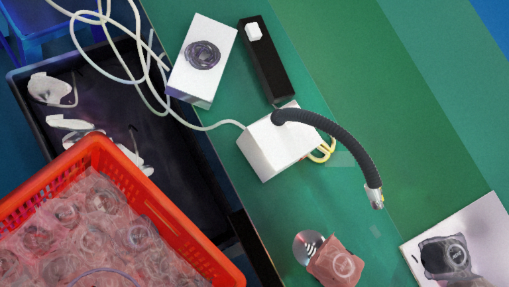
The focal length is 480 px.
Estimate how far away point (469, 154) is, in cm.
142.5
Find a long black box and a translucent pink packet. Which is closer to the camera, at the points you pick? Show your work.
Long black box: pixel (259, 35), depth ≈ 128.1 cm
Translucent pink packet: pixel (344, 272), depth ≈ 108.9 cm
Depths: 108.9 < 128.1
Closer: translucent pink packet
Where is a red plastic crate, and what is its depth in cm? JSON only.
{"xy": [187, 248], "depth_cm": 111.4}
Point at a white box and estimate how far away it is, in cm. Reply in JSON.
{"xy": [272, 133], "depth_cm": 114.5}
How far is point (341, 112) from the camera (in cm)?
134.9
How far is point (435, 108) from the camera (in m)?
1.445
